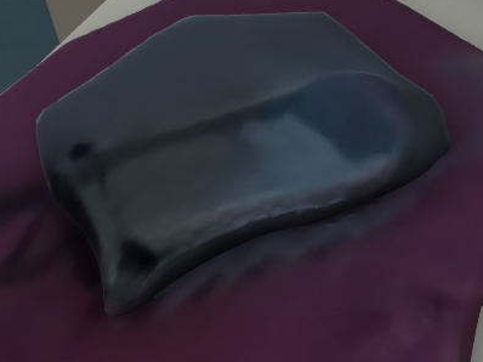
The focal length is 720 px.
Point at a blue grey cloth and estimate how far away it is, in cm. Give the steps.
Pixel: (268, 147)
Edges: (63, 208), (383, 60)
Span in the image = √((383 - 63)² + (208 - 60)²) = 353 px
Physical span ≈ 17.5 cm
Distance = focal length × physical span / span in the image = 720 × 17.5 / 353 = 35.7 cm
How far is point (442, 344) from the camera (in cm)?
28.7
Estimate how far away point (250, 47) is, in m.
0.38
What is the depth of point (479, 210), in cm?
33.1
